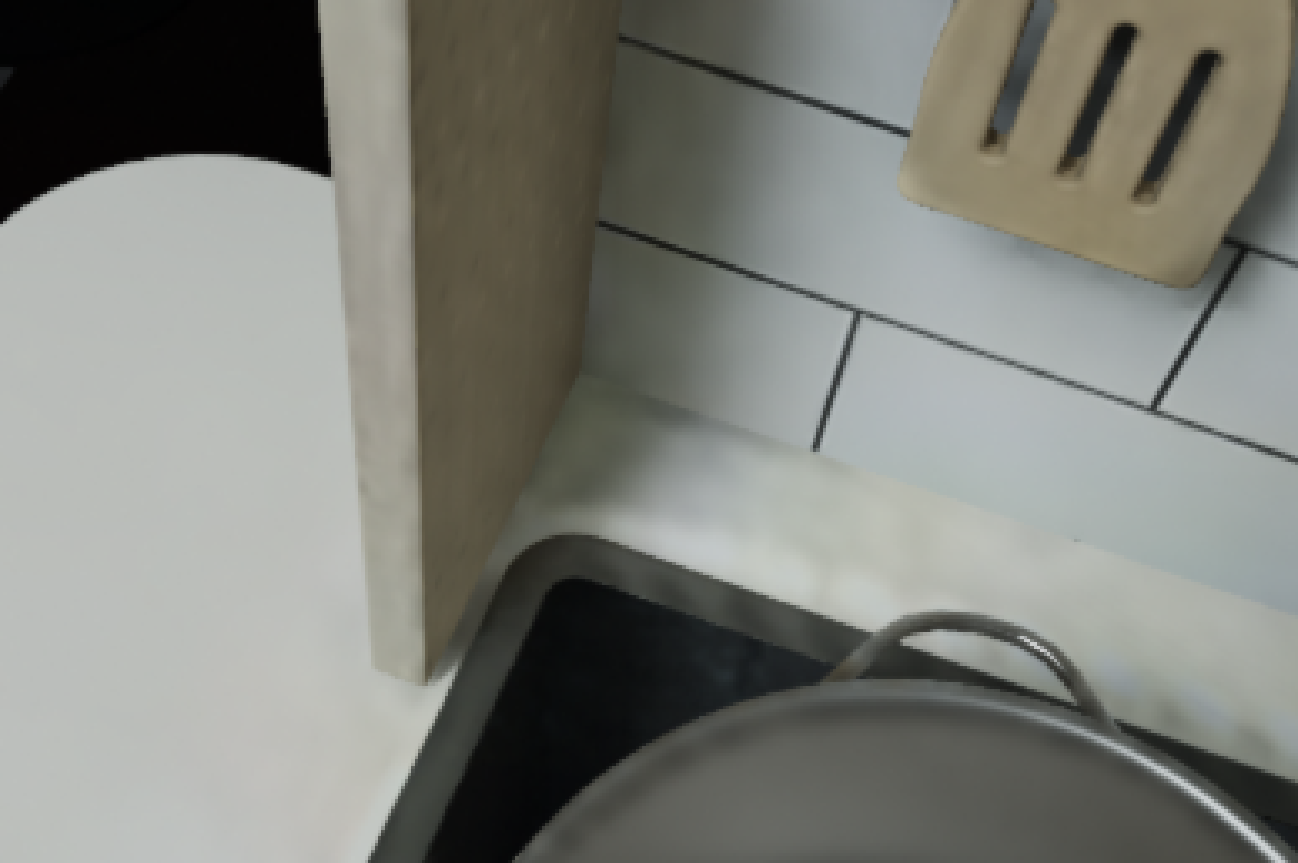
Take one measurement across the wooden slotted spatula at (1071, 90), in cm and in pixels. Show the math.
Actual size: about 4.1 cm
Opposite edges: (936, 46), (1270, 156)
Apparent size = sqrt((1270 - 936)^2 + (156 - 46)^2) = 352 px
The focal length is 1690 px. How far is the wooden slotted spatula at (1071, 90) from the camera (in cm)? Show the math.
Distance = focal length * actual size / apparent size = 1690 * 4.1 / 352 = 19.7 cm
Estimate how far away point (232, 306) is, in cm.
30.7
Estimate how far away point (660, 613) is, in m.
0.28
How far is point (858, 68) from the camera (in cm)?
23.7
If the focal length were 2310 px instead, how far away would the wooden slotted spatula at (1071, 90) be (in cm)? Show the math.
Distance = focal length * actual size / apparent size = 2310 * 4.1 / 352 = 26.9 cm
